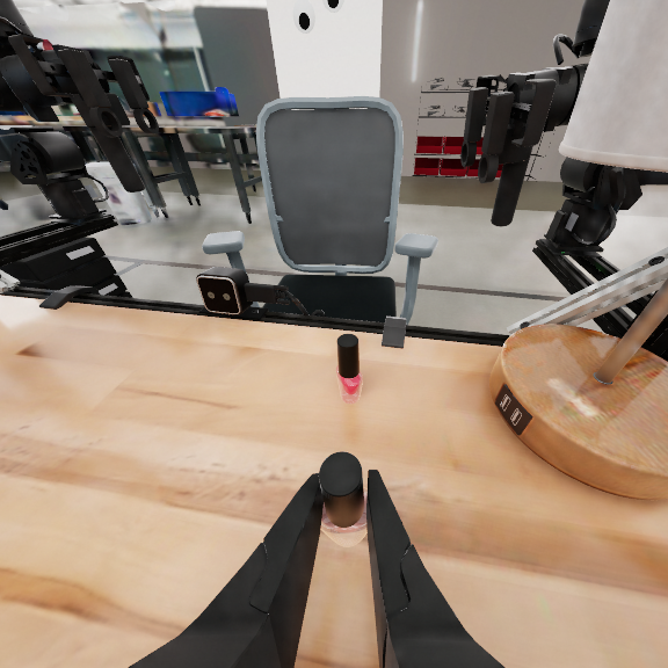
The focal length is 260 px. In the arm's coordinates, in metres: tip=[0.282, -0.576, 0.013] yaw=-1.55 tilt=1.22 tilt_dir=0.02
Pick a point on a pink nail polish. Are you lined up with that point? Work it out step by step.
Pink nail polish: at (355, 386)
Going straight down, the gripper lands at: (346, 488)
Gap right in the picture ≈ 0.002 m
Gap up in the picture ≈ 0.079 m
Picture right, in the arm's axes = (cos(yaw), sin(yaw)) = (cos(-1.55), sin(-1.55)) = (0.021, -1.000)
Picture up, in the arm's axes = (-sin(yaw), cos(yaw)) = (1.000, 0.021)
Move = gap right × picture right + gap up × picture up = 0.002 × (0.021, -1.000) + 0.079 × (1.000, 0.021) = (0.079, 0.000) m
Goal = tip + move = (0.282, -0.576) + (0.079, 0.000) = (0.361, -0.576) m
Distance to move = √(0.079² + 0.000²) = 0.079 m
Lined up (within 0.02 m)? 0.079 ≥ 0.02, so no
